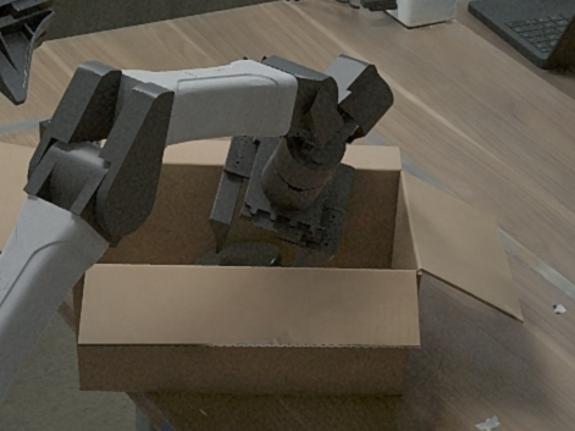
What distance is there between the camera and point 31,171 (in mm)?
1903

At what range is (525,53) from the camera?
2.986 meters

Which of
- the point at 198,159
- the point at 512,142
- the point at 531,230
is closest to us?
the point at 198,159

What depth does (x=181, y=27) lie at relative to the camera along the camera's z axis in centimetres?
292.2

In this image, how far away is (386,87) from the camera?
2144 mm

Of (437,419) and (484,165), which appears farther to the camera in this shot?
(484,165)

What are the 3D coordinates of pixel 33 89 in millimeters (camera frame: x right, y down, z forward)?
(-303, -150, 2744)

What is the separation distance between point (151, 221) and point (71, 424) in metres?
1.444

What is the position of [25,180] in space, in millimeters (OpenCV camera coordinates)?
(-252, -34, 2206)

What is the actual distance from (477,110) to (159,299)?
0.774 meters

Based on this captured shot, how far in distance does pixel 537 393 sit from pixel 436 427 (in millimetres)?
117

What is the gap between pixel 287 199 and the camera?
2.168 metres

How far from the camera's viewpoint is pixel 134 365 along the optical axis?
7.017 feet

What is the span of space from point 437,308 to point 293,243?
0.190 metres

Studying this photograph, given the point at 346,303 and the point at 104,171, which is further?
the point at 346,303

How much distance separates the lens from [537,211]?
98.28 inches

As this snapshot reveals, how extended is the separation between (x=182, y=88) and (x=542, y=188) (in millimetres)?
732

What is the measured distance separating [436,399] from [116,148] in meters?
0.461

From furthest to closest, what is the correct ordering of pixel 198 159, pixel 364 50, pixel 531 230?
pixel 364 50 > pixel 531 230 > pixel 198 159

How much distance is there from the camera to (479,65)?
2839mm

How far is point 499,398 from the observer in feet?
7.082

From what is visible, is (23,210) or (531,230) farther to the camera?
(531,230)

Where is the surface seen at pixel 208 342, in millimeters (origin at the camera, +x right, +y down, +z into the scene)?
(-69, 111, 2013)
